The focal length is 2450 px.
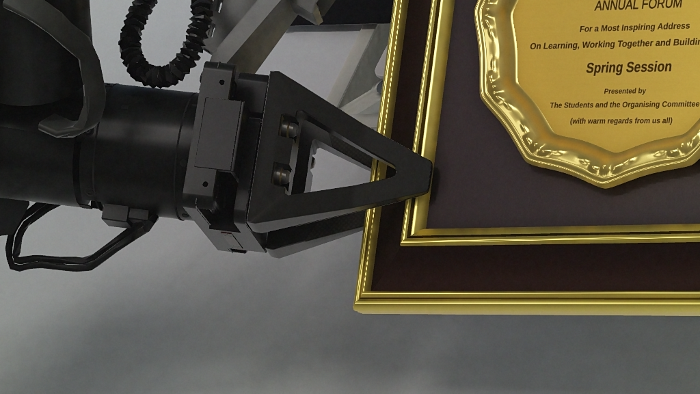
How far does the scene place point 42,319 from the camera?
1.281 meters

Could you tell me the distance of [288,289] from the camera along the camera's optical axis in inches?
47.85

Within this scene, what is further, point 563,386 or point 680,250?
point 563,386

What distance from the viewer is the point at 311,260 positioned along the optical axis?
122.2cm

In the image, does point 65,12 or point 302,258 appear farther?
point 302,258

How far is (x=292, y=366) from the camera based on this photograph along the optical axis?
46.33 inches

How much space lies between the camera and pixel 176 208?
1.078 meters

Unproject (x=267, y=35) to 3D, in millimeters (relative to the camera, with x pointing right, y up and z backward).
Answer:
(-37, 72, -1102)

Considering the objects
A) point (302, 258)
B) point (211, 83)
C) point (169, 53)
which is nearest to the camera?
point (211, 83)

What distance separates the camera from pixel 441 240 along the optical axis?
104.9 centimetres

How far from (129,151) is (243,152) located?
0.053 metres

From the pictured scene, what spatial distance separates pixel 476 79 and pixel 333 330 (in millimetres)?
174

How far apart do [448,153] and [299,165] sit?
7.7 cm

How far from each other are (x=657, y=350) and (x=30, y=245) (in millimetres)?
394

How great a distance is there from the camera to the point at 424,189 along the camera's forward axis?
105.9 centimetres

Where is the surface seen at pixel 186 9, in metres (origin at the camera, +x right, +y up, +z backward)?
(-0.095, 0.108, -1.414)

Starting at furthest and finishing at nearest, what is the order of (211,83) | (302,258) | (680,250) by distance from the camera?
(302,258)
(211,83)
(680,250)

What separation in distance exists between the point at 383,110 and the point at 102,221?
27.0 cm

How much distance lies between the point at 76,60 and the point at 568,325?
255 mm

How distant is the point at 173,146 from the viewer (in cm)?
106.6

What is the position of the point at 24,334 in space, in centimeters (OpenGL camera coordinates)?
(-17.0, -7.2, -127.8)

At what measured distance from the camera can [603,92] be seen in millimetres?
1026
